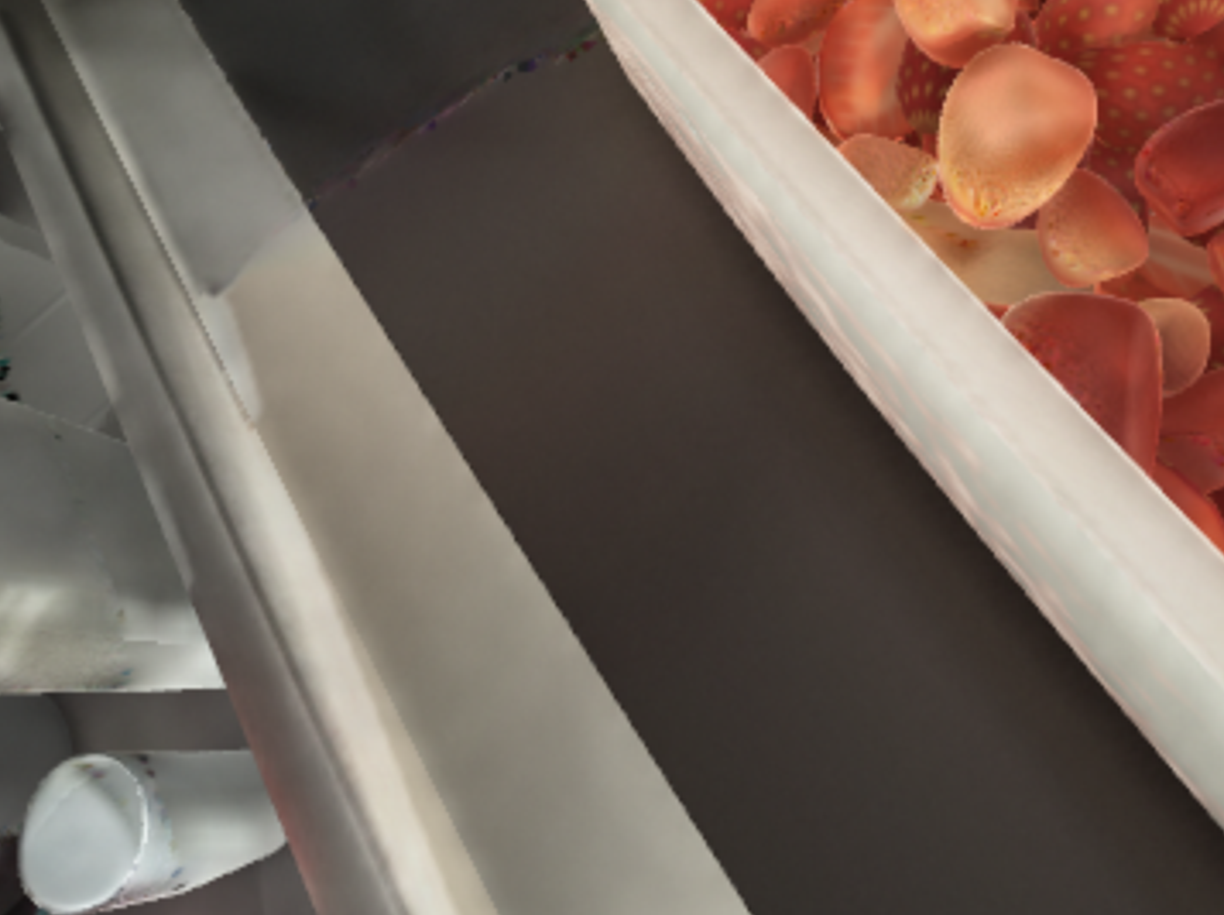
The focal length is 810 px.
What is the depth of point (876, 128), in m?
0.146
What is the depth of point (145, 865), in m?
0.385
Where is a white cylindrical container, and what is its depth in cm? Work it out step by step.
Location: (73, 844)
Endpoints: (128, 750), (161, 897)
Apparent size = sqrt((161 - 128)**2 + (897 - 750)**2) = 151 px
Real size ~ 7.4 cm
Depth = focal length * real size / apparent size = 810 * 7.4 / 151 = 39.7 cm
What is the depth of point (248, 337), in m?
0.252
